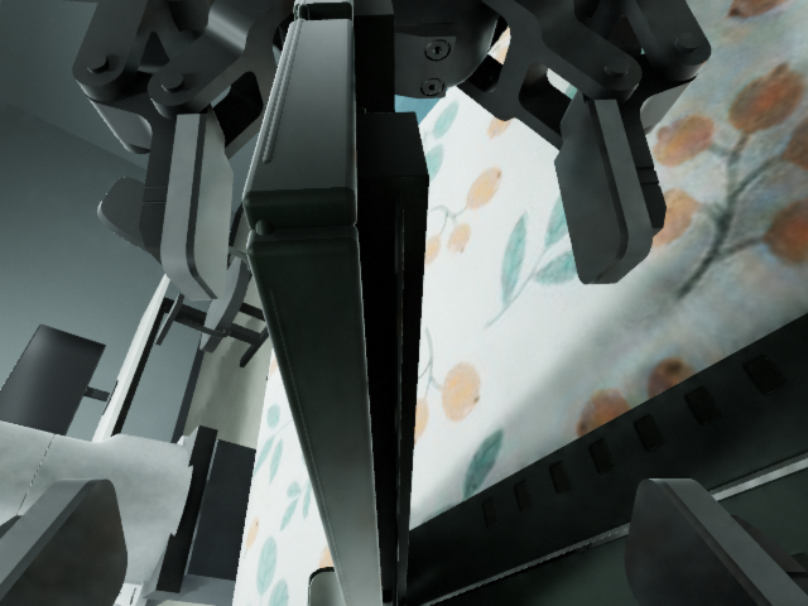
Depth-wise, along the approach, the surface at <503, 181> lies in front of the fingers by 21 centimetres.
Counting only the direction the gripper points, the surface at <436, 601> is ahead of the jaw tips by 7 centimetres.
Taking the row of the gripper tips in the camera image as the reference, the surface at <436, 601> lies below it.
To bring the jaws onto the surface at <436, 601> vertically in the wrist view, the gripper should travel 11 centimetres down.
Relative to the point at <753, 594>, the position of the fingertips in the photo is higher.
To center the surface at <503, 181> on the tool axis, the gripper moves 7 centimetres to the right and 4 centimetres up.
